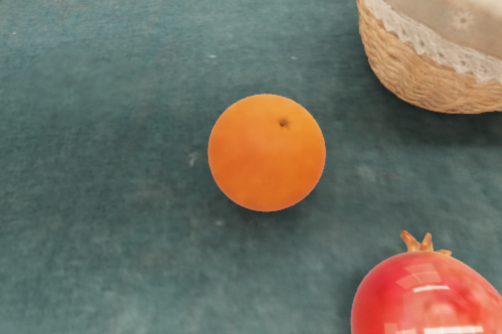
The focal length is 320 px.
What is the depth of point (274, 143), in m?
0.18
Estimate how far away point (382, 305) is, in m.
0.15
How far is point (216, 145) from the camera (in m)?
0.19
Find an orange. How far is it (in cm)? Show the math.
Location: (283, 165)
Edge pixels: (208, 152), (325, 152)
Size in pixels = 325 − 208 = 117 px
Physical size ≈ 7.3 cm
Depth = focal length × physical size / size in pixels = 320 × 7.3 / 117 = 20.0 cm
